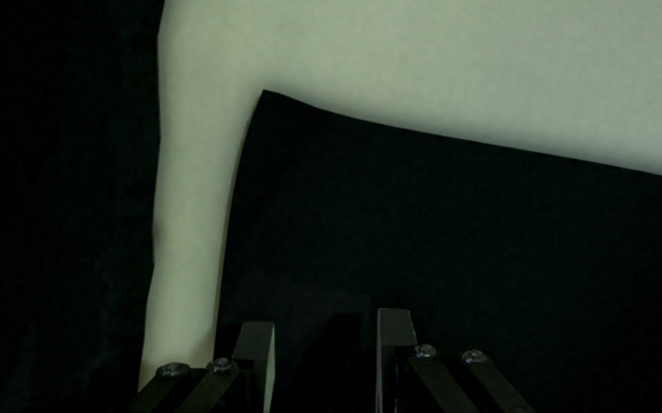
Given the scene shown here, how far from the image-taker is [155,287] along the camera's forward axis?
254 mm

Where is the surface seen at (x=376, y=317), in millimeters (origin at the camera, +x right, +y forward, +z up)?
(13, 249, -31)

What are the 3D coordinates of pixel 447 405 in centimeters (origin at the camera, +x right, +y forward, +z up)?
(2.1, 16.5, -3.7)

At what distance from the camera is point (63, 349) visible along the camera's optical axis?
25.8 cm

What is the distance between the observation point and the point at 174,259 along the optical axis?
24.9 cm

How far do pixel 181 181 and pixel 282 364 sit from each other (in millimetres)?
62

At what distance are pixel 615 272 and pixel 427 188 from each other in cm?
5.8

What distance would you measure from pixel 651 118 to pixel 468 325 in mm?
75

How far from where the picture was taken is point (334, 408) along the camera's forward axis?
0.267m

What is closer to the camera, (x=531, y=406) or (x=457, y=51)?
(x=457, y=51)

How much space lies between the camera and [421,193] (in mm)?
229

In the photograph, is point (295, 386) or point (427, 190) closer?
point (427, 190)

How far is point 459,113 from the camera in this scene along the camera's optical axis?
223 mm

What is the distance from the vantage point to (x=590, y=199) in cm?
22.9

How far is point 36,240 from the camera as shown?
0.240 m

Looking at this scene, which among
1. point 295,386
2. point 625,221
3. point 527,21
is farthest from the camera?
point 295,386

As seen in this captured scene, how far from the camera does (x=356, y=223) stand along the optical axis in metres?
0.234

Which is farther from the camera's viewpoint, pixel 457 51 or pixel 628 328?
pixel 628 328

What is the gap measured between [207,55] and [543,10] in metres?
0.081

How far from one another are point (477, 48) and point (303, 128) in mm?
46

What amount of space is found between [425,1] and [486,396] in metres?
0.093

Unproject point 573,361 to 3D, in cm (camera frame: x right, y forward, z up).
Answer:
(6.9, 25.6, -4.5)

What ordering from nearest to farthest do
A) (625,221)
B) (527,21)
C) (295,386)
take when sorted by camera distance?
1. (527,21)
2. (625,221)
3. (295,386)
